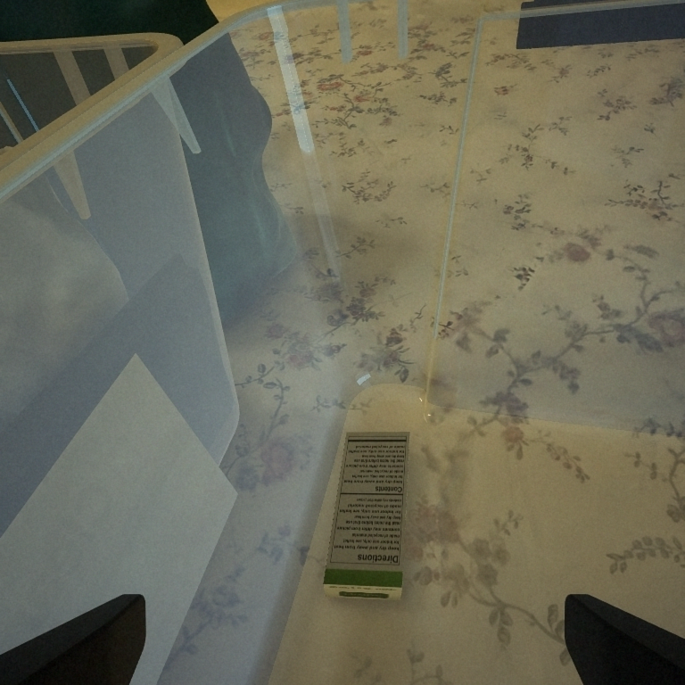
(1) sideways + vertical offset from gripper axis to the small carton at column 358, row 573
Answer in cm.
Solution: 0.7 cm to the right and 8.3 cm down
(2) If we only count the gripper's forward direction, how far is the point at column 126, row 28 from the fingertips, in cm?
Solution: 19.3 cm
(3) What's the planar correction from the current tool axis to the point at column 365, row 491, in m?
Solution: 0.012 m to the right and 0.048 m down
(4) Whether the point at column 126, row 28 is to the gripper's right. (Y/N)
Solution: N
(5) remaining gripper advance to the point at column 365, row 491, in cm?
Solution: 21.4 cm
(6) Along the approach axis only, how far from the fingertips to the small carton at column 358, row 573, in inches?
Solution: 7.1 in
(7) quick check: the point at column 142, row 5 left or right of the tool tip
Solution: left
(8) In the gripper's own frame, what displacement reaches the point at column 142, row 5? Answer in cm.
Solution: 12.0 cm to the left, 24.7 cm up and 19.5 cm forward
